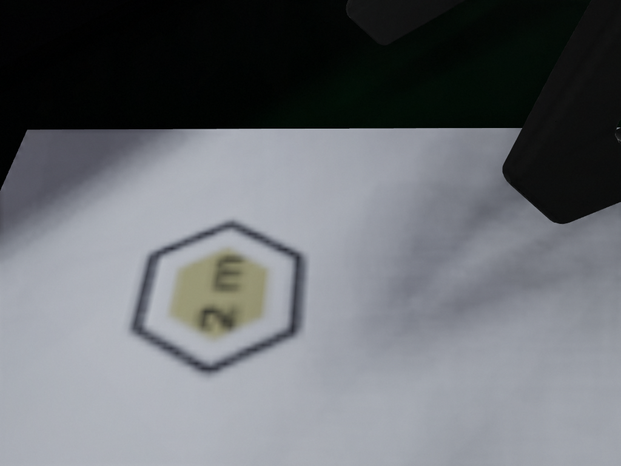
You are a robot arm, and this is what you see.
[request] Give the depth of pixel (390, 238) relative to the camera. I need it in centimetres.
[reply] Estimated at 16.6 cm.
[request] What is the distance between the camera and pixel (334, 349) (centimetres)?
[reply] Pixel (334, 349) sits about 14.8 cm away.
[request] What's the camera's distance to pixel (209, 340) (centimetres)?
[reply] That's 15.1 cm.
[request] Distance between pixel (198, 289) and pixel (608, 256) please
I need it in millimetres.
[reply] It comes to 94 mm.
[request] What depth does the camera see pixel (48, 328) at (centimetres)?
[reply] It's roughly 15.5 cm from the lens.
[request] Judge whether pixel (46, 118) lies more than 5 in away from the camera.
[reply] yes
